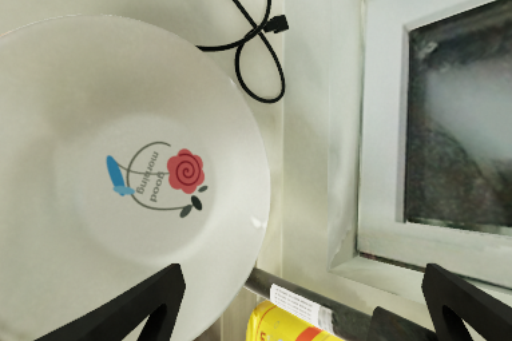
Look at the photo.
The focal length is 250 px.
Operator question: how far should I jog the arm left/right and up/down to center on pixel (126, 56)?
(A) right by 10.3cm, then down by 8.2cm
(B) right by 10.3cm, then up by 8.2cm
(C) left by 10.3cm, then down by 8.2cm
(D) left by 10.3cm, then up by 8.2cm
D
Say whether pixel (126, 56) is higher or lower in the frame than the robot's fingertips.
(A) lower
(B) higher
B
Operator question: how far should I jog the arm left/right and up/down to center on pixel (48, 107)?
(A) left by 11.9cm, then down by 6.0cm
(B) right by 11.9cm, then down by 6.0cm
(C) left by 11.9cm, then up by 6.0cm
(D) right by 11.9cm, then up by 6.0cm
C
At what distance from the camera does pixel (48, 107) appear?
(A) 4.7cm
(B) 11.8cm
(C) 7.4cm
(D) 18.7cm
B
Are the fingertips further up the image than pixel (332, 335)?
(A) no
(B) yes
B
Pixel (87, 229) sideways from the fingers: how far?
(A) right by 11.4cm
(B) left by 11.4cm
B
